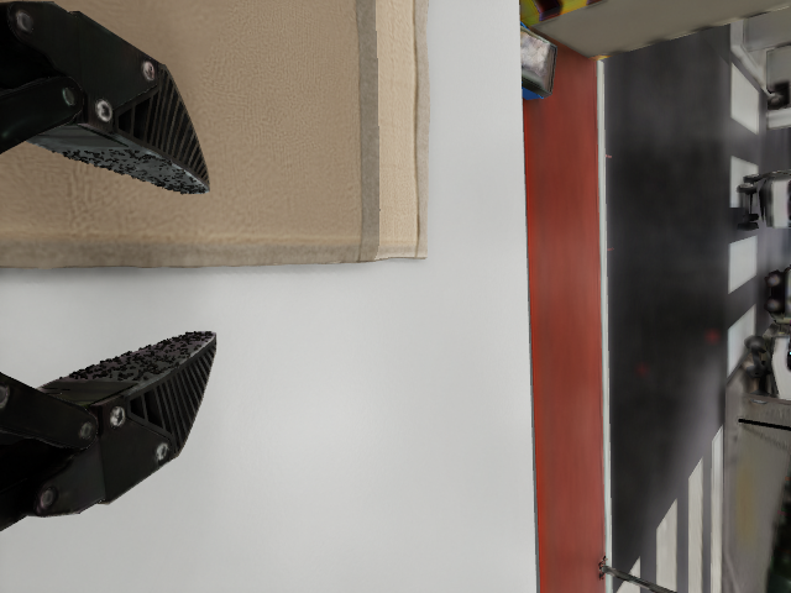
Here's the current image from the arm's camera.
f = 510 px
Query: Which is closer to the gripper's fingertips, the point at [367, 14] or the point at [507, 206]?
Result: The point at [367, 14].
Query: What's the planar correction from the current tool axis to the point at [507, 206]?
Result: 14.7 cm right; 5.0 cm up.
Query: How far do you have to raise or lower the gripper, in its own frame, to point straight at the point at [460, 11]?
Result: 19.7 cm up.
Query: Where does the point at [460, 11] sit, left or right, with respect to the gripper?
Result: Right.
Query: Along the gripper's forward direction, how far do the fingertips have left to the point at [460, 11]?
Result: Approximately 23.3 cm.
